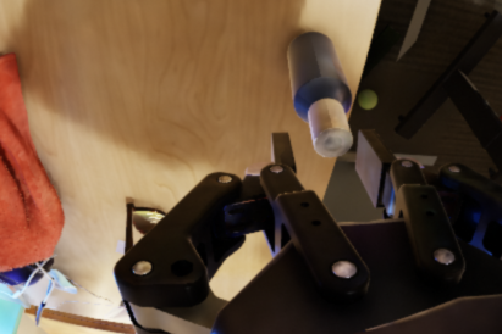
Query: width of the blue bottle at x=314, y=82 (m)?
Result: 0.034 meters.
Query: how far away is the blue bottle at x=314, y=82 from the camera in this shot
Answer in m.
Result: 0.198 meters.
